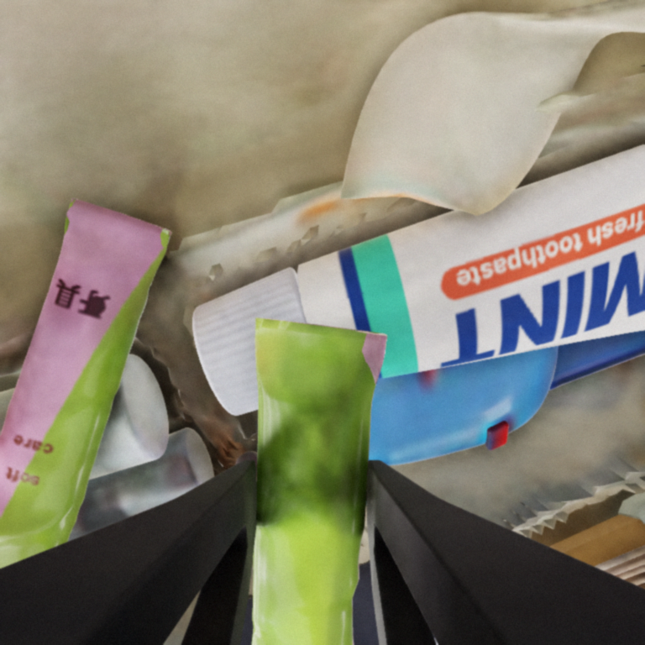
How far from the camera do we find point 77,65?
11.3 centimetres

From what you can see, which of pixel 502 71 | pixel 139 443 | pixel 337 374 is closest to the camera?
pixel 337 374

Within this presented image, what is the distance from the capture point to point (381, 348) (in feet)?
0.314

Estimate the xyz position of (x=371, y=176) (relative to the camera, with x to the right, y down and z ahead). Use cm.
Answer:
(1.3, -3.8, 13.1)

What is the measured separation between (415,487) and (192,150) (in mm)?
113

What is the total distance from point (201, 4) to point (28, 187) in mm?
77

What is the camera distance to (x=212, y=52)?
12.6cm

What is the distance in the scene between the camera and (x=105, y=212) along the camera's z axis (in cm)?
12.8

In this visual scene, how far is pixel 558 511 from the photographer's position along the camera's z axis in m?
0.172

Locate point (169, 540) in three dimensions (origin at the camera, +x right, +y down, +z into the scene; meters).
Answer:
(-0.017, 0.025, 0.057)

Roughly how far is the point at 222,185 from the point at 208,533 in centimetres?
10.2

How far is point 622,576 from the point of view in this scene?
15.7 cm

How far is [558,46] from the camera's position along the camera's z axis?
117 mm

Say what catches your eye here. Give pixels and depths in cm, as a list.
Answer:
- green packet (295, 441): 10.2 cm

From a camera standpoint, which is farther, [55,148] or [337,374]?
[55,148]

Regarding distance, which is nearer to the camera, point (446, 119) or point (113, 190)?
point (446, 119)

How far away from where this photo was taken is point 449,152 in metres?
0.123

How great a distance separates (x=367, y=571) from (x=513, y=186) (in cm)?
14.0
